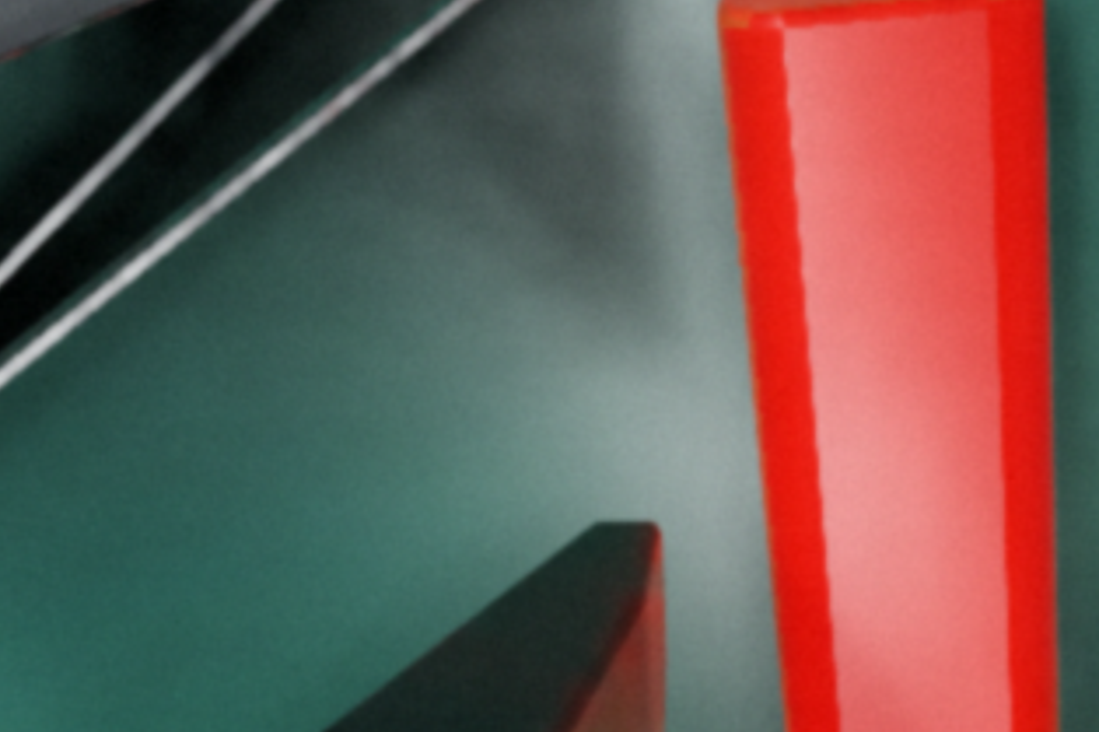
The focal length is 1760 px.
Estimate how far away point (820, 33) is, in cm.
10.7
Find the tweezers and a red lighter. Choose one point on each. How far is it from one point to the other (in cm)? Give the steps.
Tweezers: pixel (288, 145), depth ≈ 11.2 cm
Red lighter: pixel (950, 534), depth ≈ 12.1 cm
Difference in the image plane ≈ 5.1 cm
Depth difference = 12.1 - 11.2 = 0.9 cm
Distance = √(difference in the image plane² + depth difference²) = √(5.1² + 0.9²) = 5.2 cm
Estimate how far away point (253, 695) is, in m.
0.14
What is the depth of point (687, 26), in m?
0.12
